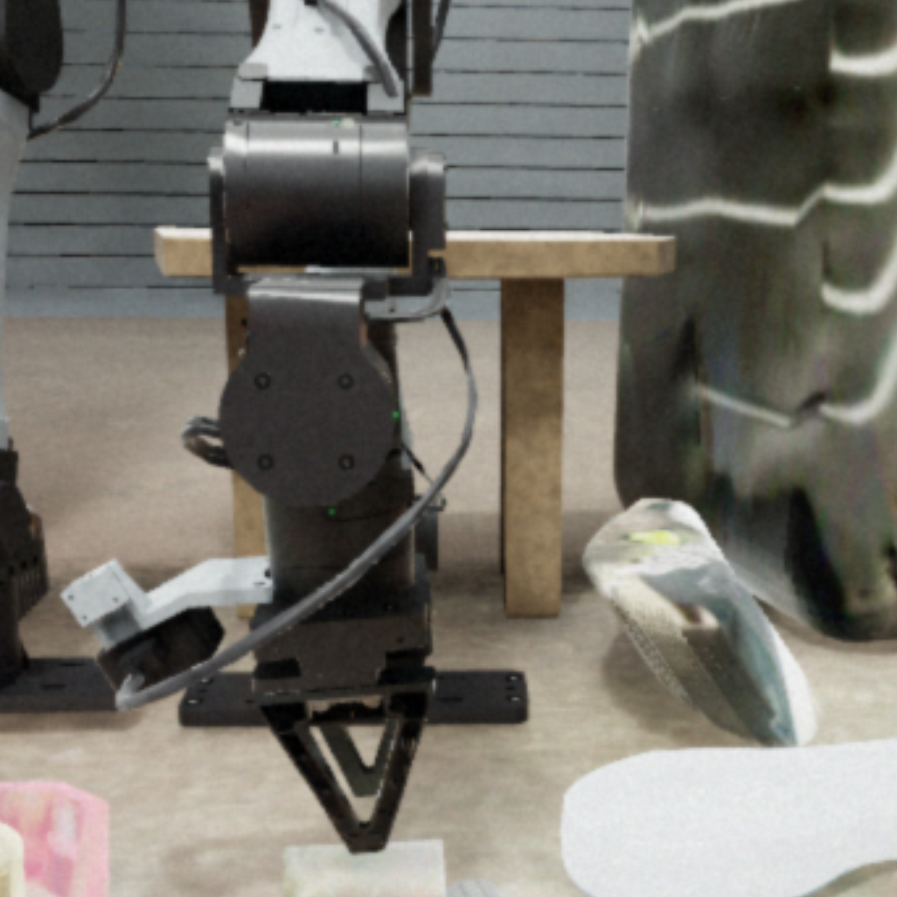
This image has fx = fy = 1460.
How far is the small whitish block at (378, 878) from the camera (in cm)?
59.3
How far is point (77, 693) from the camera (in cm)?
81.7
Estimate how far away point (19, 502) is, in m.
0.81
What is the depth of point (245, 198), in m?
0.52
